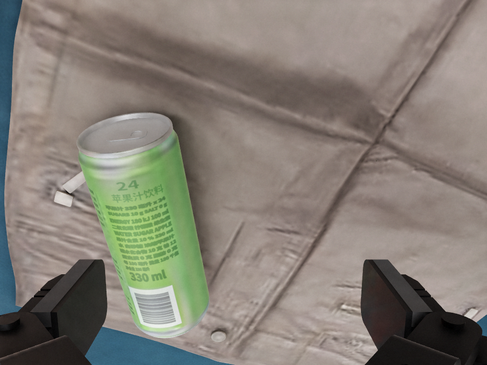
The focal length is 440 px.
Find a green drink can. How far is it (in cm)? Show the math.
Position in the image: (160, 306)
Edges: (117, 116), (189, 331)
Size in the image = sqrt((189 - 117)^2 + (331 - 116)^2) = 227 px
Physical size: about 15.0 cm
Distance from the camera = focal length * physical size / size in the image = 440 * 15.0 / 227 = 29.1 cm
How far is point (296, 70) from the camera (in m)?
0.260
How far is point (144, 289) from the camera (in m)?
0.272
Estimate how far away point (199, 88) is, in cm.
25.8
